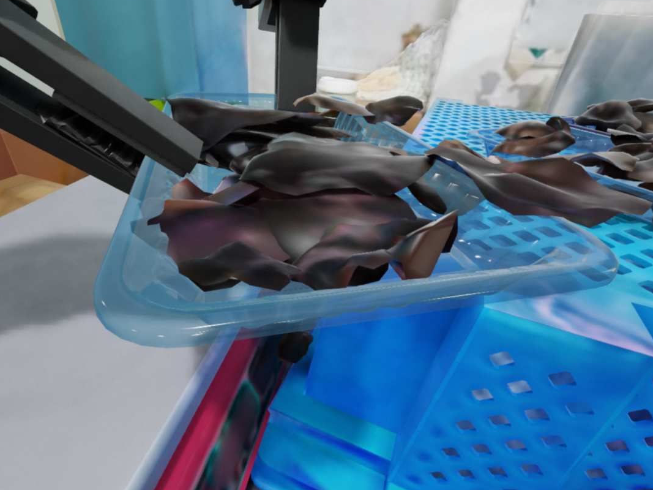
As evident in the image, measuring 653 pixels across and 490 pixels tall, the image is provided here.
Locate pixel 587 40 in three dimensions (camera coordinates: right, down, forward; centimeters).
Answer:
(44.9, -35.4, 64.4)

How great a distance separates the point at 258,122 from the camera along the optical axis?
153 mm

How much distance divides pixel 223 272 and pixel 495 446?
0.156 m

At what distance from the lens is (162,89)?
146.5 cm

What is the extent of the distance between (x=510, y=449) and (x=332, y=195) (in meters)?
0.145

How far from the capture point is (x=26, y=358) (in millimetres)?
155

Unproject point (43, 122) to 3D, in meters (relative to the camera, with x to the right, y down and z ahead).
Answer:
(-0.093, -0.040, 0.107)

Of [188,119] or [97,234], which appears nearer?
[188,119]

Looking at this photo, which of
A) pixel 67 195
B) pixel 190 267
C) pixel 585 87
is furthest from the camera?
pixel 585 87

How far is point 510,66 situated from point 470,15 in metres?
0.146

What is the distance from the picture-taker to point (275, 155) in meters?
0.118

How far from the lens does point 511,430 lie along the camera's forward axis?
0.154 m

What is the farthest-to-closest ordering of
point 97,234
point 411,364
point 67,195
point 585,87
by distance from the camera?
point 585,87
point 67,195
point 97,234
point 411,364

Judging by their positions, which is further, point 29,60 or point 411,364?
point 411,364

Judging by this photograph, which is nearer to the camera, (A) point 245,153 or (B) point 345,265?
(B) point 345,265

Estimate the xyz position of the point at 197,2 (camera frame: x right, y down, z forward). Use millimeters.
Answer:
(-479, -886, 1250)

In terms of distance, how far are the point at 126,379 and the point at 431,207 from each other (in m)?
0.158

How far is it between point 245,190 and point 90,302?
5.95 inches

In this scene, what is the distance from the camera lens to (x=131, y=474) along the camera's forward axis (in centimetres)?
12.0

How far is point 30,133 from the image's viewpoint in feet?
0.346

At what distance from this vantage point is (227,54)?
1.330 m

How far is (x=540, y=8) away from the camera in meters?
0.767

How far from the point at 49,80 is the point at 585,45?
0.819 m
